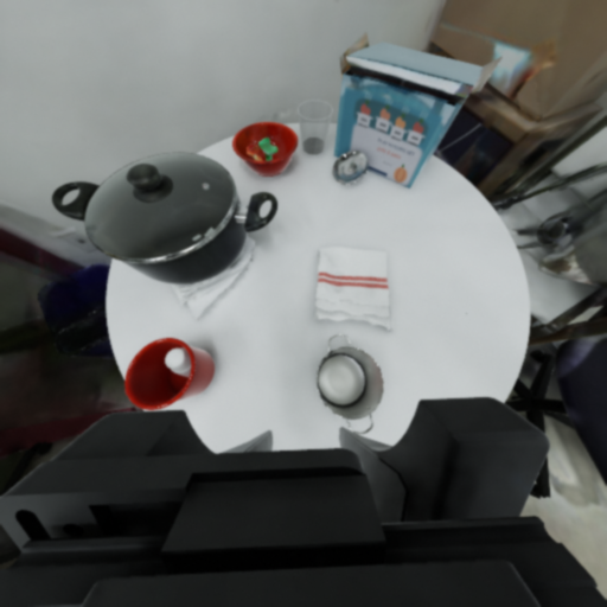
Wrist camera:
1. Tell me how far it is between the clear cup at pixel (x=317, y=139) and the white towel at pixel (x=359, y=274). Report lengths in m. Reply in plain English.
My estimate is 0.400 m.
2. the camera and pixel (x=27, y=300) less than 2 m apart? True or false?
True.
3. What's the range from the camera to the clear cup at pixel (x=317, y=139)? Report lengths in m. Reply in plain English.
0.495 m.
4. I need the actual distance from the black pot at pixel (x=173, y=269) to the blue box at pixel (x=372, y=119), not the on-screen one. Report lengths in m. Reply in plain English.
I'd say 0.527 m.
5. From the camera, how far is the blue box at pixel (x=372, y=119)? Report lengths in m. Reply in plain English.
Roughly 0.420 m from the viewpoint.
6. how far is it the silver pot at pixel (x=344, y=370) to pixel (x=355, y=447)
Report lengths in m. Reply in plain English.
About 0.242 m.
